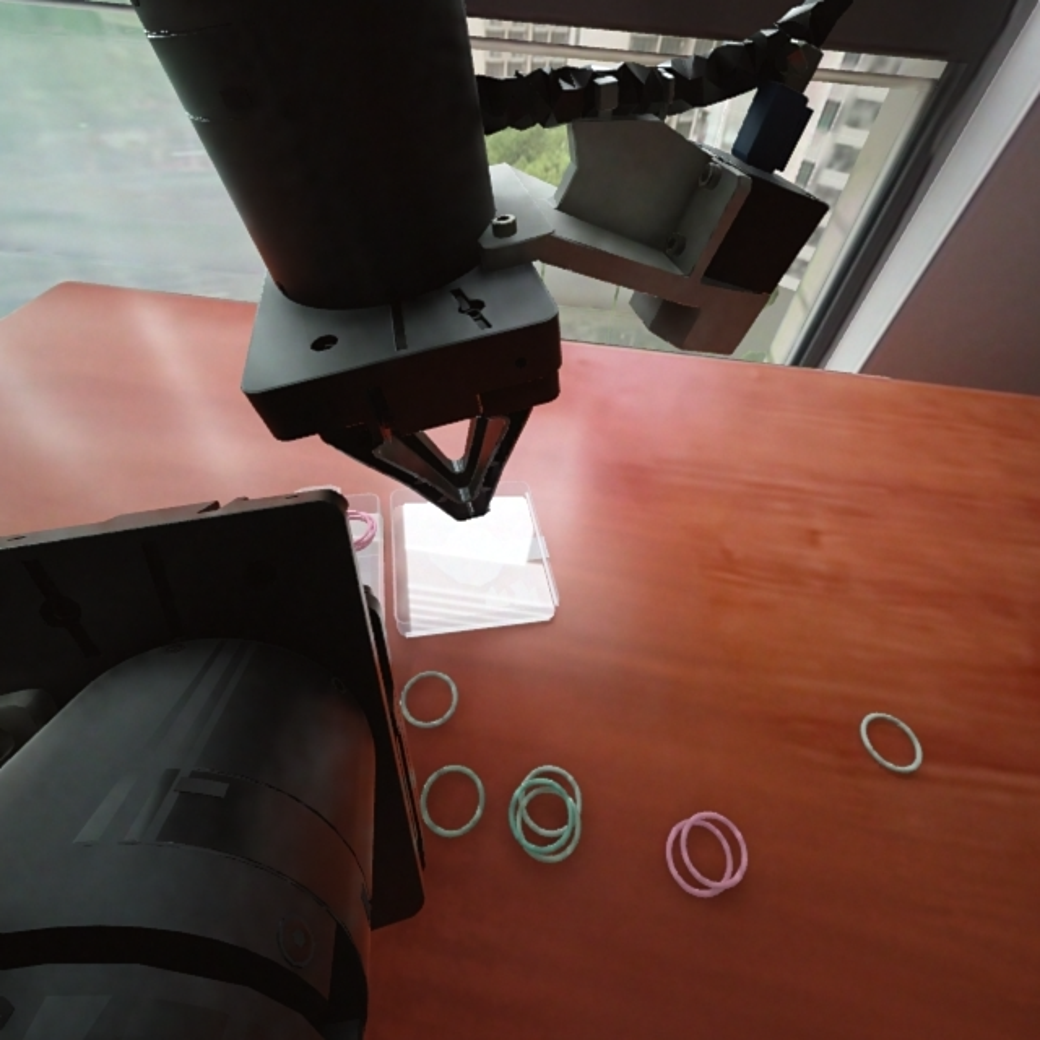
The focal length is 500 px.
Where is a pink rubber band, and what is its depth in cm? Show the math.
Position in the image: (720, 818)
Opposite edges: (681, 850), (745, 850)
Apparent size = 745 − 681 = 64 px
Actual size ≈ 2.1 cm
Distance = focal length × actual size / apparent size = 500 × 2.1 / 64 = 16.4 cm
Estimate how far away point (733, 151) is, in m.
0.130
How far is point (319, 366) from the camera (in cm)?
9.6
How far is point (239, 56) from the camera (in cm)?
7.7
